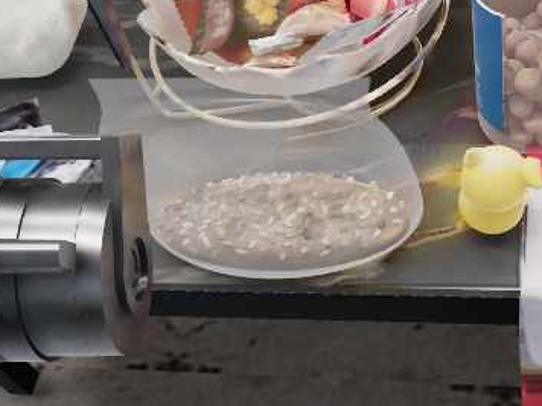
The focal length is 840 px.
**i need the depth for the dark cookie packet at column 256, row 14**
It's about 74.2 cm away.

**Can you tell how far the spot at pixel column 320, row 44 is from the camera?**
Estimated at 65.3 cm.

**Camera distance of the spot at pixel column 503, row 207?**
The depth is 60.7 cm.

